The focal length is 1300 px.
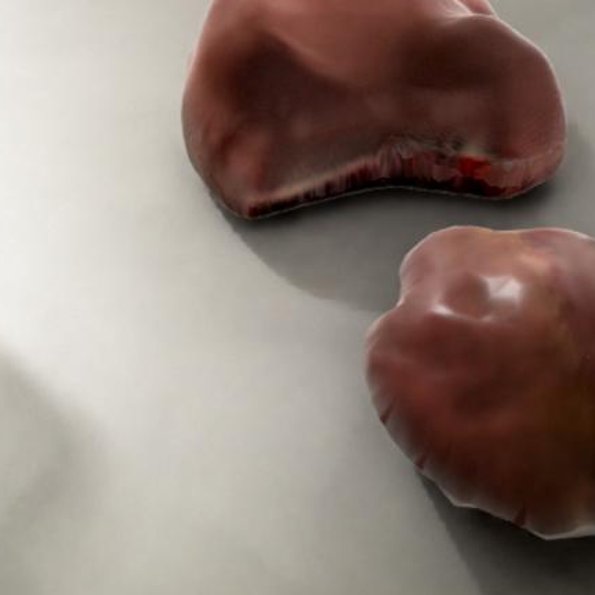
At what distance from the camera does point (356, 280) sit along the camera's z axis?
14.13 inches

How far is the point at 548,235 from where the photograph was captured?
0.299 metres

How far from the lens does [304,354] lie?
1.107ft

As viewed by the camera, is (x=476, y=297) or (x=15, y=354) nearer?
(x=476, y=297)

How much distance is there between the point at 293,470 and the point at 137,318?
0.070m

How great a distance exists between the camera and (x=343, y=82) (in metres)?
0.371

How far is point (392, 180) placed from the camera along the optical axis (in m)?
0.384

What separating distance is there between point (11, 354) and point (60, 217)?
5.9 centimetres

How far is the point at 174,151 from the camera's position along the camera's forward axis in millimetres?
410

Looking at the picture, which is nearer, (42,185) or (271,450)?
(271,450)

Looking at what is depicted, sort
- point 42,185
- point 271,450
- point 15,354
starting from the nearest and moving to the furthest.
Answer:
point 271,450
point 15,354
point 42,185

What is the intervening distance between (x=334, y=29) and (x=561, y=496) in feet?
0.562

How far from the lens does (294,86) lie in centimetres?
36.9

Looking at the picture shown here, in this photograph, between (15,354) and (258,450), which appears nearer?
(258,450)

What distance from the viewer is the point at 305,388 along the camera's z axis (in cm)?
32.8

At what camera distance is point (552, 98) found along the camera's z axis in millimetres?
371

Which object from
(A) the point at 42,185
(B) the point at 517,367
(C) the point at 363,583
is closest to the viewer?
(B) the point at 517,367

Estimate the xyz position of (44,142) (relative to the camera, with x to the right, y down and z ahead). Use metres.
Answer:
(-0.081, -0.050, 0.416)

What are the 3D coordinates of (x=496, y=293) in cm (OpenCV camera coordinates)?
(4.2, -0.1, 27.2)

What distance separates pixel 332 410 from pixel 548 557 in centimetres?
6.5

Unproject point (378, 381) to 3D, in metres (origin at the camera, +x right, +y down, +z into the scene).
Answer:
(0.018, 0.018, 0.284)

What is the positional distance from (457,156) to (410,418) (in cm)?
12.6

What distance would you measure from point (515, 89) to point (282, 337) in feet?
0.317
